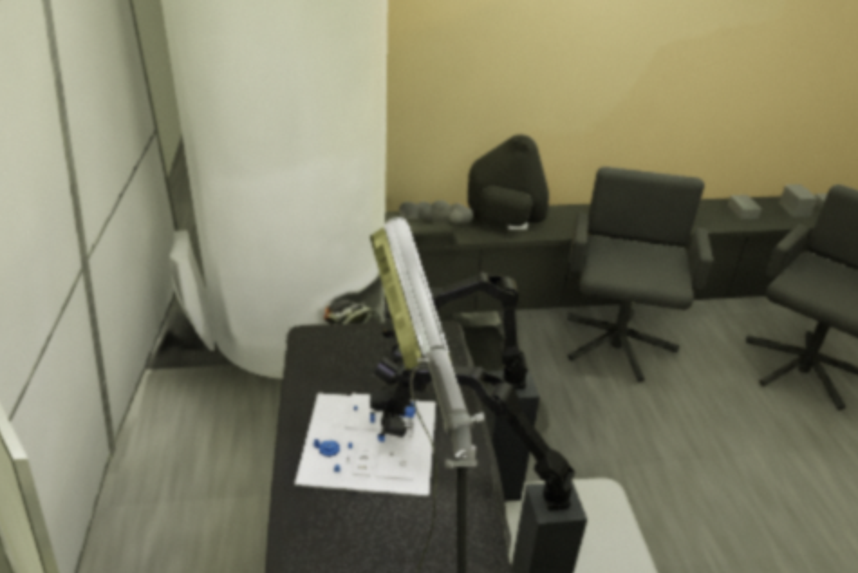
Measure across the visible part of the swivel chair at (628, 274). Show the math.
Real size ≈ 61.1 cm
Endpoints: (569, 267), (704, 284)
Size in pixels = √((704 - 569)² + (284 - 267)²) = 136 px
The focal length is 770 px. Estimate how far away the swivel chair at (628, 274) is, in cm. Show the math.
Depth = focal length × real size / size in pixels = 770 × 61.1 / 136 = 345.9 cm
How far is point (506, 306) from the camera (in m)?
2.337
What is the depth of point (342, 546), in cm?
203.9
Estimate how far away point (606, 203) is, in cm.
374.0
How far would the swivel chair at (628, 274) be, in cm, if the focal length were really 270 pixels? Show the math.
Depth = focal length × real size / size in pixels = 270 × 61.1 / 136 = 121.3 cm
